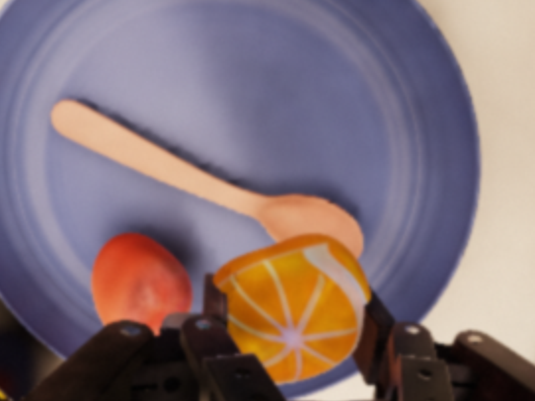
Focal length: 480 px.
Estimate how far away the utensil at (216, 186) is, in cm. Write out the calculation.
Actual size ≈ 16.6 cm
Edges: (51, 122), (362, 244)
Size in the image = sqrt((362 - 51)^2 + (244 - 122)^2) = 334 px
Depth = focal length * actual size / size in the image = 480 * 16.6 / 334 = 23.9 cm
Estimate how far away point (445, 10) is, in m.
0.193
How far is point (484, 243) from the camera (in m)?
0.241
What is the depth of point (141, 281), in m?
0.211
